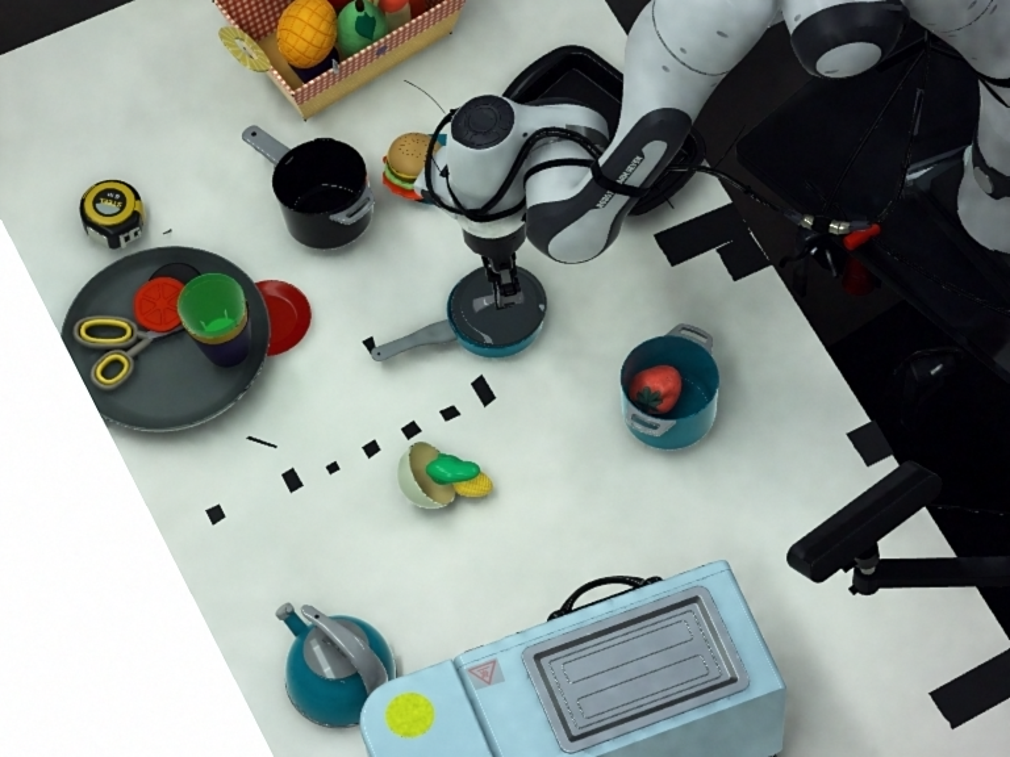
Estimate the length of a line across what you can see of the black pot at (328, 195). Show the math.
Actual size ≈ 11.3 cm
Edges: (275, 197), (360, 155)
Size in pixels = sqrt((360 - 275)^2 + (197 - 155)^2) = 95 px
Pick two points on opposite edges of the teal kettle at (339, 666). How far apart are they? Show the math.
Actual size ≈ 12.6 cm
Edges: (332, 615), (348, 727)
Size in pixels = sqrt((348 - 332)^2 + (727 - 615)^2) = 113 px
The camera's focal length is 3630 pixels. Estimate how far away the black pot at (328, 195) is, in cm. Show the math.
Distance from the camera = focal length * actual size / size in pixels = 3630 * 11.3 / 95 = 431.8 cm
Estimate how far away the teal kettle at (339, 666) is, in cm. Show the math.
Distance from the camera = focal length * actual size / size in pixels = 3630 * 12.6 / 113 = 404.8 cm
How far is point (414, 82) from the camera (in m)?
4.461
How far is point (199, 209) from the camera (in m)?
4.379
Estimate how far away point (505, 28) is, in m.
4.496
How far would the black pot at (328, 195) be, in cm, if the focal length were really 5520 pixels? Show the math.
Distance from the camera = focal length * actual size / size in pixels = 5520 * 11.3 / 95 = 656.6 cm
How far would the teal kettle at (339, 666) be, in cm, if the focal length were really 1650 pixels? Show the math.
Distance from the camera = focal length * actual size / size in pixels = 1650 * 12.6 / 113 = 184.0 cm
